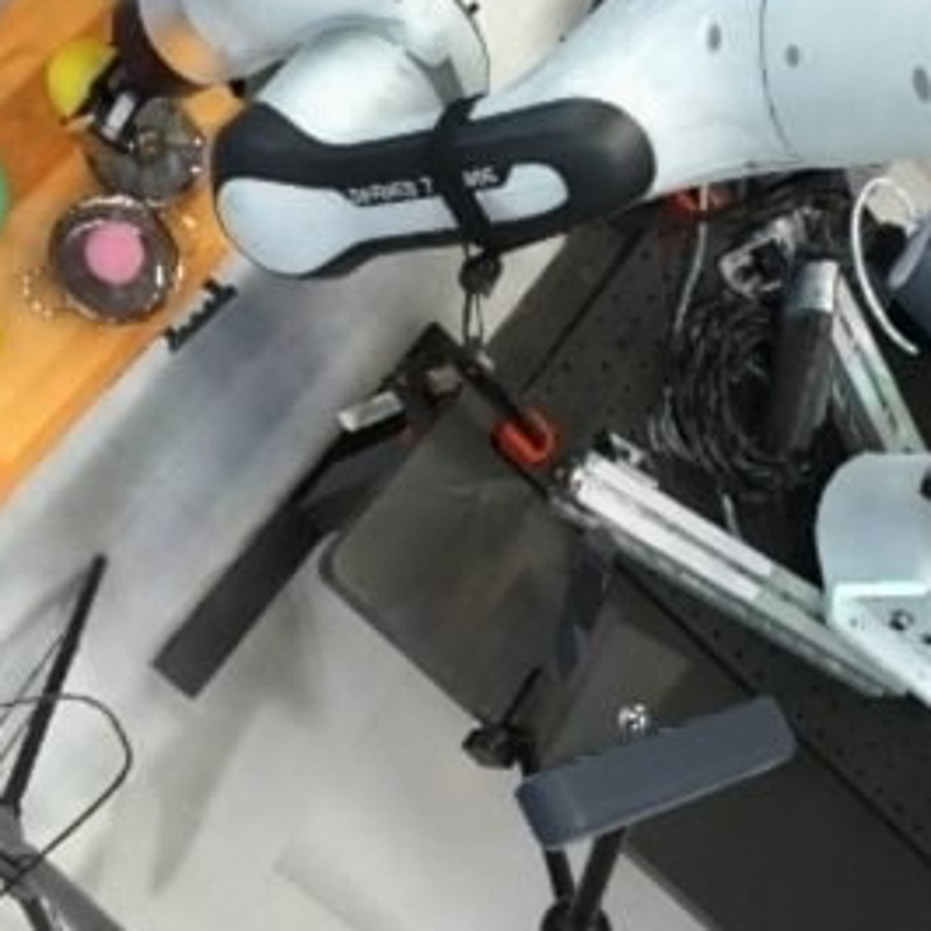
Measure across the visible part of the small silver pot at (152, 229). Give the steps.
True span: about 10.0 cm
Edge pixels: (49, 251), (181, 271)
Span in the image = sqrt((181 - 49)^2 + (271 - 251)^2) = 134 px
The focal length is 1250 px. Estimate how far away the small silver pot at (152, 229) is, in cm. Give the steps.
Distance = focal length * true span / span in the image = 1250 * 10.0 / 134 = 93.3 cm
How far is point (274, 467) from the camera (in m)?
1.617
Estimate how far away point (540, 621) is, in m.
0.929
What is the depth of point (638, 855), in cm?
94.3
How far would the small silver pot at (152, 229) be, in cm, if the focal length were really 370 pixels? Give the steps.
Distance = focal length * true span / span in the image = 370 * 10.0 / 134 = 27.6 cm
